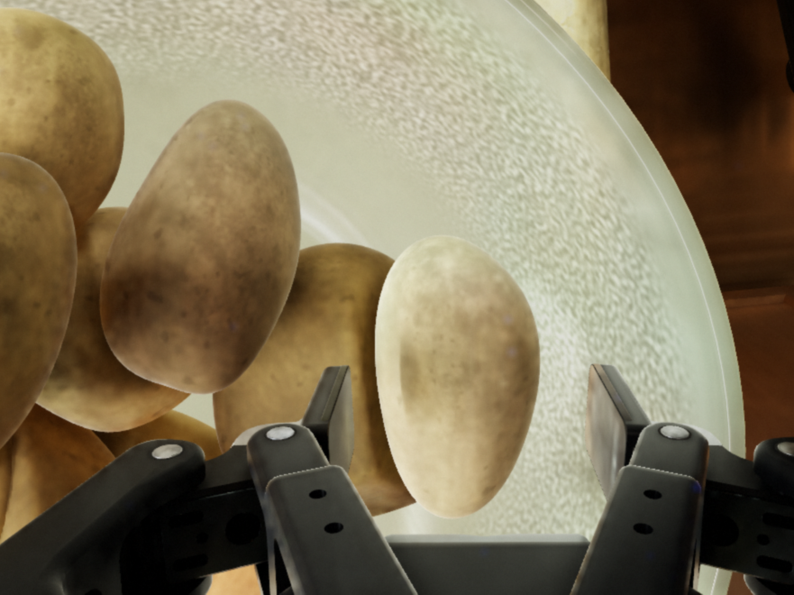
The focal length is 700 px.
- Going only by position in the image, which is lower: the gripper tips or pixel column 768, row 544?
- Pixel column 768, row 544.
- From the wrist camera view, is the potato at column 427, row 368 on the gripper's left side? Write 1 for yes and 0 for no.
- 1
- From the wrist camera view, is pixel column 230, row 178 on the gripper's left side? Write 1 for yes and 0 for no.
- 1
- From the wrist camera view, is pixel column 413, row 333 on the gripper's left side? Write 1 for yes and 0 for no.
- 1
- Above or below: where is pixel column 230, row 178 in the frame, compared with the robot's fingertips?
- Above.
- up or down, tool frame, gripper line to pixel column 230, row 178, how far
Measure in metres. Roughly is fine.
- 0.05 metres up.
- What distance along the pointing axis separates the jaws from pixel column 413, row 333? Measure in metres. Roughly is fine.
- 0.01 metres.
